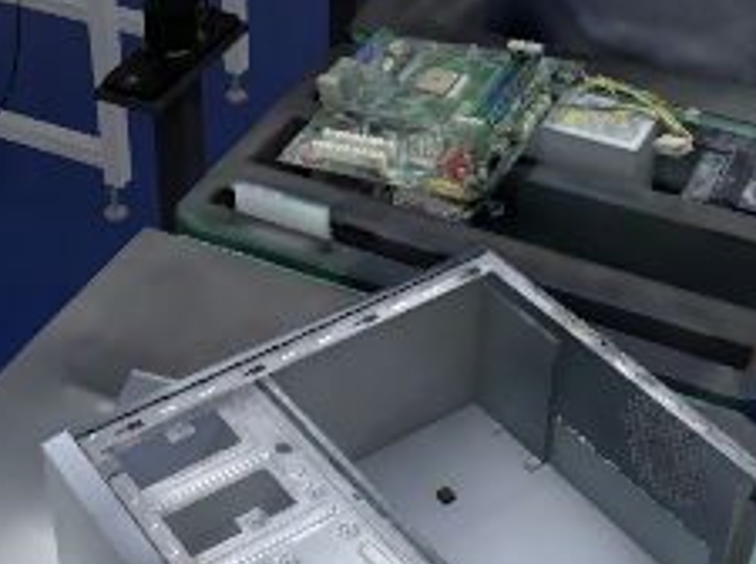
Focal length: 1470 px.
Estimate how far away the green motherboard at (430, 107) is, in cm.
160.7
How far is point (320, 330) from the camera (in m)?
1.050
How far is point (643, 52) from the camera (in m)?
1.651
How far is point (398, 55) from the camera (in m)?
1.660
